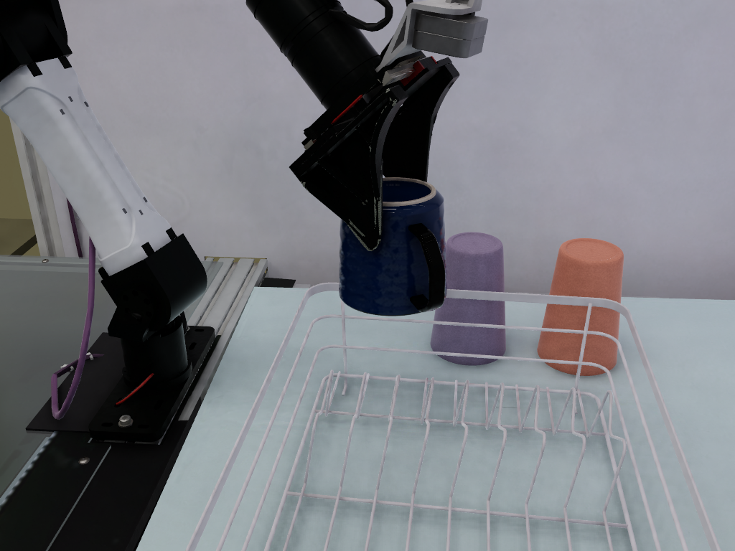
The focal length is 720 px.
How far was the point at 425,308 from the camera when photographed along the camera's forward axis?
1.777 ft

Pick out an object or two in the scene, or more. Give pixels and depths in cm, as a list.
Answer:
- white wire dish rack (451, 294): 71.0 cm

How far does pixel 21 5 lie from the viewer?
25.39 inches

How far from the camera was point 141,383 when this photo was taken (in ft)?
2.40

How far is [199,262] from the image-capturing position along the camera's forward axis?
72.2cm

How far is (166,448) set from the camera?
67.5cm

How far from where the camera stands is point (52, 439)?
2.237 feet

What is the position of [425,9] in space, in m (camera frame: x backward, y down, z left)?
(-0.475, -0.174, -0.038)

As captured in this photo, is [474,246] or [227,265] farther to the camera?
[227,265]

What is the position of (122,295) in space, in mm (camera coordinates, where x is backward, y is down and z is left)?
(-677, 18, 229)

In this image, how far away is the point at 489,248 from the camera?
76.7cm

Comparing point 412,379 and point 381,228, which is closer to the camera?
point 381,228

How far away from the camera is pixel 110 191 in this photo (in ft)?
2.17

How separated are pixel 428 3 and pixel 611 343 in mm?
444

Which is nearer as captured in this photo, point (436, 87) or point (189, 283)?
point (436, 87)

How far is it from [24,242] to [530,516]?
3.756 ft

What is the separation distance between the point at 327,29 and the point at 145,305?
12.19 inches

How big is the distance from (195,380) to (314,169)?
0.35 m
